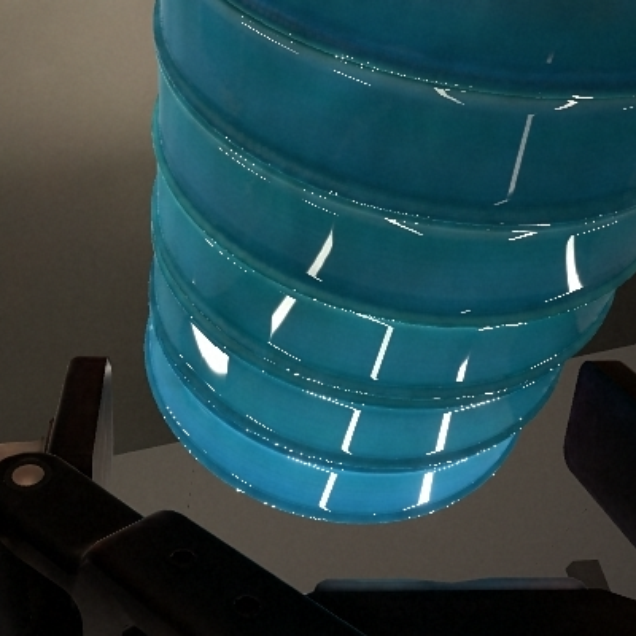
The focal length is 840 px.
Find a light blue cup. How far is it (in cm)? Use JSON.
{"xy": [546, 277], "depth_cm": 9.6}
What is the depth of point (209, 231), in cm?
10.7
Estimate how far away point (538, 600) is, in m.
0.09
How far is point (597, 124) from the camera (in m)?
0.08
